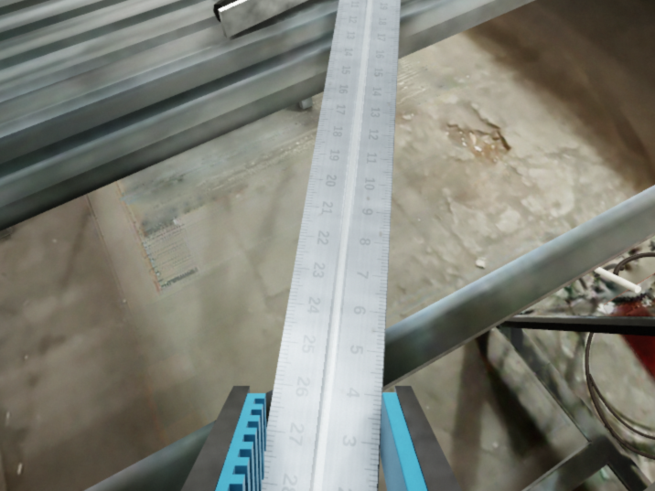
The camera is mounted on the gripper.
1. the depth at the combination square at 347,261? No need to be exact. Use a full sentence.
The camera's distance to the combination square at 347,261 comes out to 4 inches.
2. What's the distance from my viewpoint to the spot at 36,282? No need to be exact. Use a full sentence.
The camera sees the spot at 36,282 at a depth of 42 inches.
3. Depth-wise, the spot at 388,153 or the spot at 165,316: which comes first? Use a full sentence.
In this photo, of the spot at 388,153 and the spot at 165,316, the one closer to the camera is the spot at 388,153.
